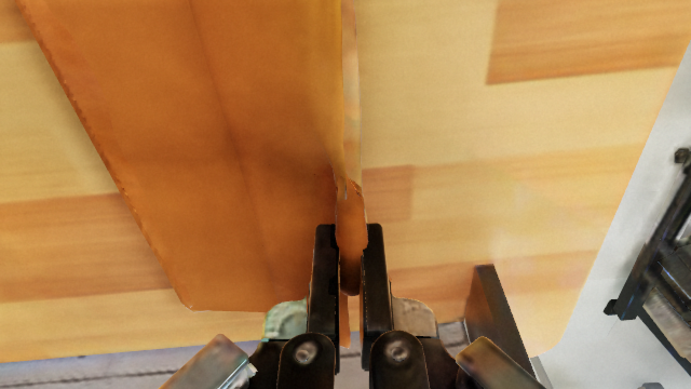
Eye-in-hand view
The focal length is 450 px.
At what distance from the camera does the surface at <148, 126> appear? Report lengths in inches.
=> I'd estimate 5.7 inches.
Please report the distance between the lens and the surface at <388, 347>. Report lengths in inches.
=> Approximately 4.0 inches.
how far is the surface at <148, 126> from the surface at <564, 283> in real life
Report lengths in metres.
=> Around 0.206 metres, point to point.
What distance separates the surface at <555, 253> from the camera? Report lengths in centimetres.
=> Somewhere near 21.5 centimetres.
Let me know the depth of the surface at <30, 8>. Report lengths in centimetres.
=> 12.2 centimetres, roughly.
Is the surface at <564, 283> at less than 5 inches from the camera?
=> no
